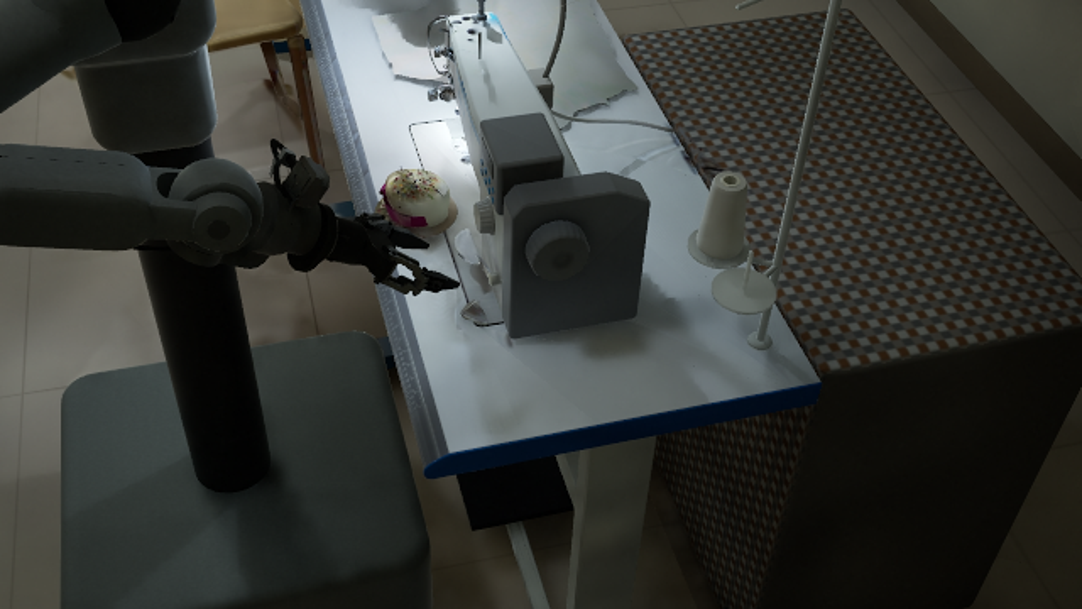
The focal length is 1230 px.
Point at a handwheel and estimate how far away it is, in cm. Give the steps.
Pixel: (557, 239)
Edges: (531, 264), (584, 237)
Size in the image = √((584 - 531)² + (264 - 237)²) = 59 px
Actual size ≈ 7.4 cm
Depth = focal length × actual size / size in the image = 1230 × 7.4 / 59 = 154.3 cm
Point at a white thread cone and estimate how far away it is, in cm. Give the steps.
Pixel: (729, 237)
Edges: (718, 258), (725, 171)
Size in the image = √((725 - 718)² + (258 - 171)²) = 87 px
Actual size ≈ 11.4 cm
Depth = focal length × actual size / size in the image = 1230 × 11.4 / 87 = 161.2 cm
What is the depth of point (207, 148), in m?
1.641
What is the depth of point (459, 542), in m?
2.344
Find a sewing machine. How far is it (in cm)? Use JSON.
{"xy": [526, 151], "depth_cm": 151.8}
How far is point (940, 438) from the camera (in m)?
1.841
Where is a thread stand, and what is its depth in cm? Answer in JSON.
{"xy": [756, 290], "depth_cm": 153.0}
